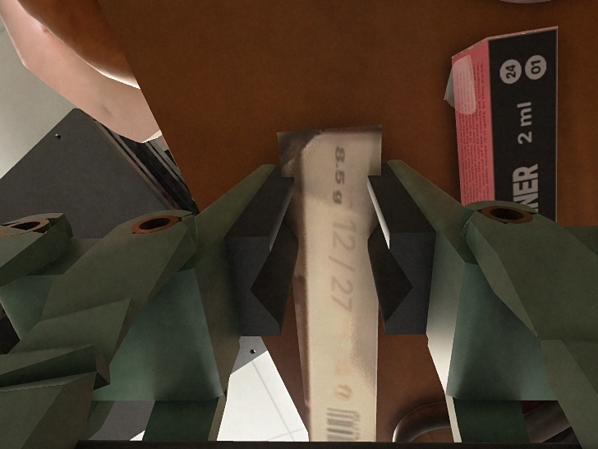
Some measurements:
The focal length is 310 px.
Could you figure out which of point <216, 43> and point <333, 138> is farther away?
Point <216, 43> is the farther one.
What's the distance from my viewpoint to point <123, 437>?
Looks like 27.8 in.
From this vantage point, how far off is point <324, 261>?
3.6 in, roughly.
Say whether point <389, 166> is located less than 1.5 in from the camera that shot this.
nope
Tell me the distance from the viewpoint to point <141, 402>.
26.5 in.
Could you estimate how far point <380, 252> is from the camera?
About 2.9 in.
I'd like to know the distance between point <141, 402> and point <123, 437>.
Straight line: 4.1 in.
